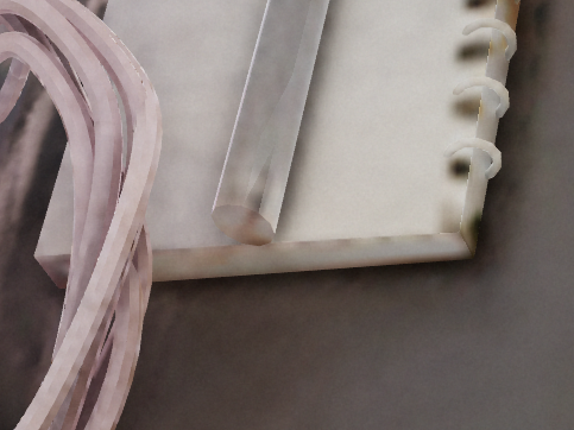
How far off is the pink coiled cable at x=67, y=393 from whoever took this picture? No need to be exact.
It's about 11 inches away.
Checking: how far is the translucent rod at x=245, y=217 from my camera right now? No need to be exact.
The translucent rod at x=245, y=217 sits about 12 inches away.
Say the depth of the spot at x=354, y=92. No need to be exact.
13 inches from the camera.
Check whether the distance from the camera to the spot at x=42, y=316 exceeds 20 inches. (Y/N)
N
